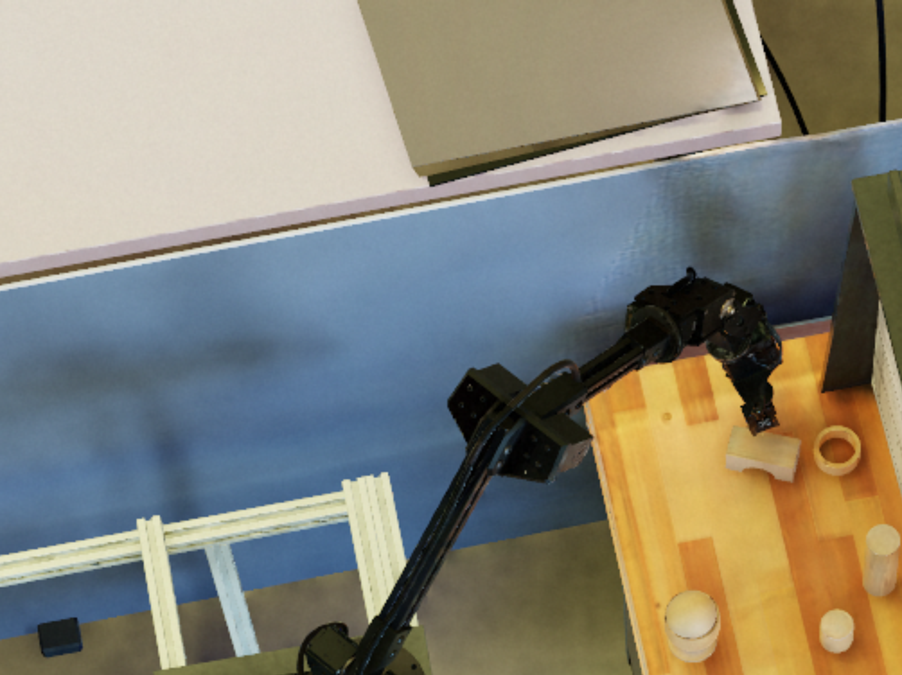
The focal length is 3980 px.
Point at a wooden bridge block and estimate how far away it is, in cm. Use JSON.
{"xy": [759, 455], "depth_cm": 343.2}
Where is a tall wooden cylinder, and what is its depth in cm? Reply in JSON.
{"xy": [881, 568], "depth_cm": 335.8}
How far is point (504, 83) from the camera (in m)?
3.397
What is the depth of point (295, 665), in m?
3.302
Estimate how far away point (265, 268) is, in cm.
335.5
